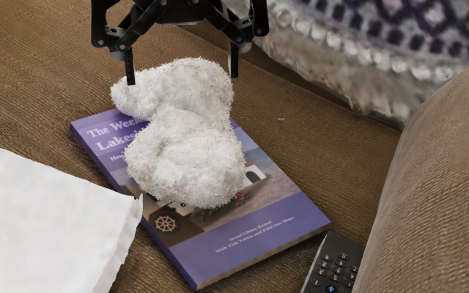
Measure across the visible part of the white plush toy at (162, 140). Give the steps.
Physical size ~ 10.0 cm
Edges: (124, 148), (230, 126)
Apparent size = sqrt((230 - 124)**2 + (148 - 126)**2) = 108 px
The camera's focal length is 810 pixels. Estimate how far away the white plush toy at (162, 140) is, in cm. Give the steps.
Depth = focal length * physical size / apparent size = 810 * 10.0 / 108 = 75.0 cm
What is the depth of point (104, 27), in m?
0.68
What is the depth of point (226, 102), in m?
0.79
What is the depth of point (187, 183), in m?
0.70
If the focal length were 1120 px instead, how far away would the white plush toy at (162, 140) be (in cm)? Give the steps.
Depth = focal length * physical size / apparent size = 1120 * 10.0 / 108 = 103.7 cm
